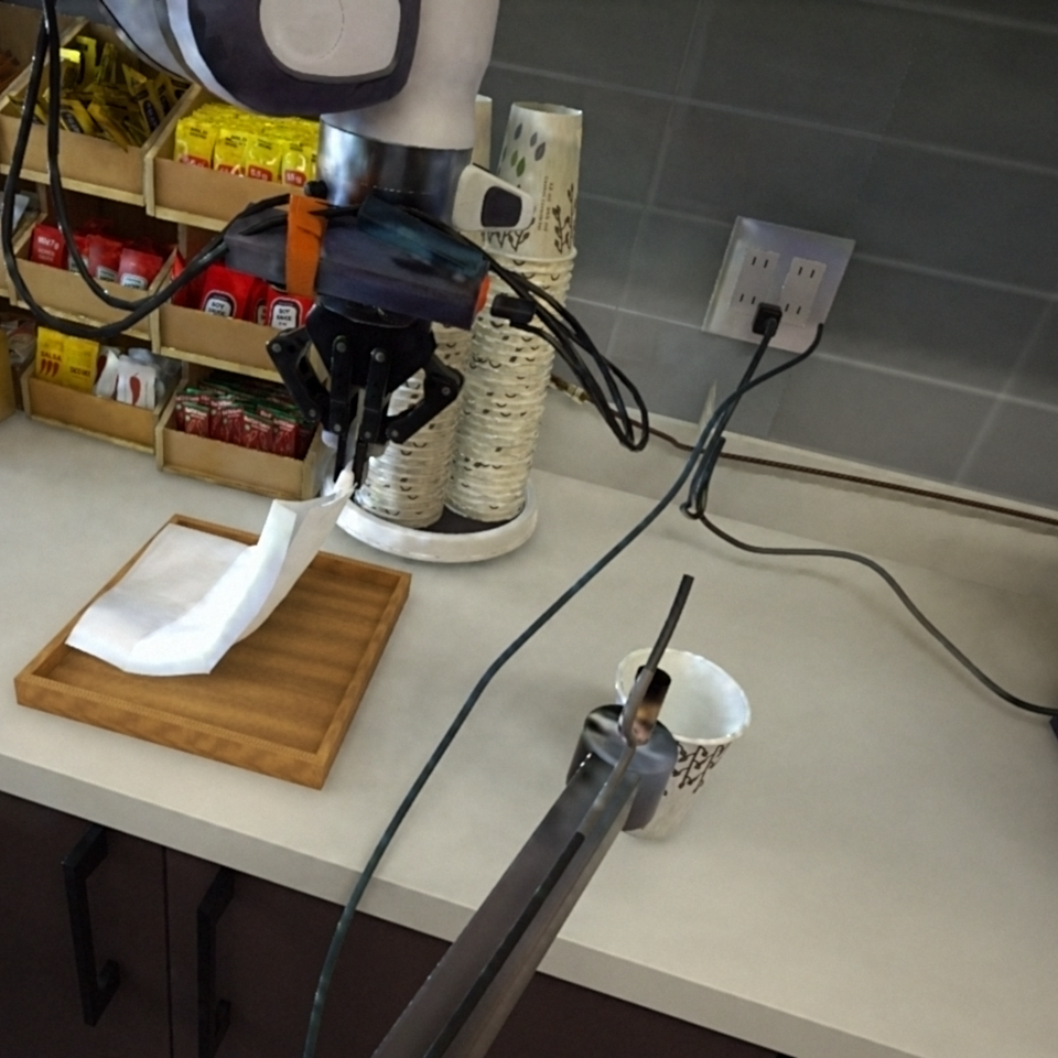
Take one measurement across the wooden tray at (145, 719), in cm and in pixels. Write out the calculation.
Physical size ≈ 21.3 cm
Edges: (24, 685), (311, 766)
Size in the image = √((311 - 24)² + (766 - 685)²) = 298 px
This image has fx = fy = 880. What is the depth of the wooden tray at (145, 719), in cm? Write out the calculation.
Distance = focal length · physical size / size in the image = 880 · 21.3 / 298 = 62.9 cm
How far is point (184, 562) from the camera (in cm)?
76.3
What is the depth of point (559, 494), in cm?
101.4
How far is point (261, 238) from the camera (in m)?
0.448
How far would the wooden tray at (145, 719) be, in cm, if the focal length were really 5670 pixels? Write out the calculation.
Distance = focal length · physical size / size in the image = 5670 · 21.3 / 298 = 405.3 cm
